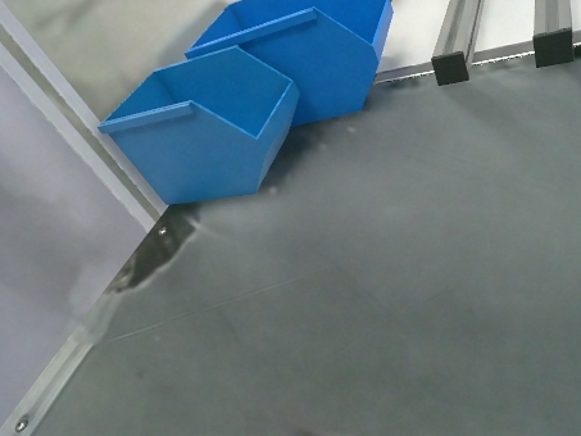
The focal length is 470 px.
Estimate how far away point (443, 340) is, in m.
0.263
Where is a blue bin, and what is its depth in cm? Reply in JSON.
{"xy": [168, 128], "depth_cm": 41.5}
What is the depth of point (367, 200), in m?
0.377
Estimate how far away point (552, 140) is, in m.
0.347
